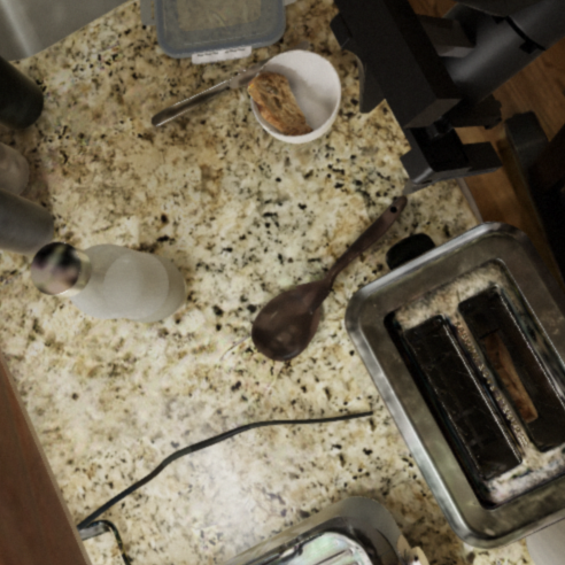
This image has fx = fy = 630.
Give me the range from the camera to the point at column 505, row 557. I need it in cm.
approximately 71.5 cm
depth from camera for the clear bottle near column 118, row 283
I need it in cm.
approximately 59.7 cm
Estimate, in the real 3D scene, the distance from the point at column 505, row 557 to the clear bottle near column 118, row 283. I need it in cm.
approximately 52.3 cm
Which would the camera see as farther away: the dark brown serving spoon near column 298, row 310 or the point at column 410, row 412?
the dark brown serving spoon near column 298, row 310
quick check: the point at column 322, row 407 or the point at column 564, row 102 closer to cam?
the point at column 322, row 407
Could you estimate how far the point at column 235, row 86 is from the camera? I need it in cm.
approximately 81.2 cm
